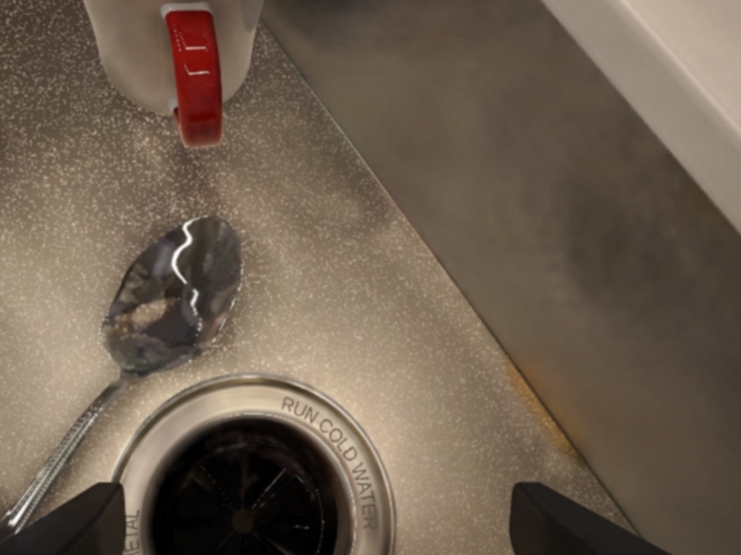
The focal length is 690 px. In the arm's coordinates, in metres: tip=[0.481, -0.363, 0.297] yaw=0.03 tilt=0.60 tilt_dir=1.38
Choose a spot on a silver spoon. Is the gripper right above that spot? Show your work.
Silver spoon: at (203, 269)
Spot straight below the gripper: (226, 518)
Error right in the image ≈ -0.018 m
Error up in the image ≈ 0.106 m
Image right, in the arm's axes = (cos(yaw), sin(yaw)) = (cos(0.03), sin(0.03)) = (1.000, 0.030)
Image up, in the arm's axes = (-sin(yaw), cos(yaw)) = (-0.030, 1.000)
Move = error right × image right + error up × image up = -0.018 × (1.000, 0.030) + 0.106 × (-0.030, 1.000) = (-0.021, 0.105) m
New position = tip + move = (0.481, -0.363) + (-0.021, 0.105) = (0.460, -0.258) m
Length of the move = √((-0.021)² + 0.105²) = 0.107 m
Lined up (within 0.02 m)? 0.107 ≥ 0.02, so no
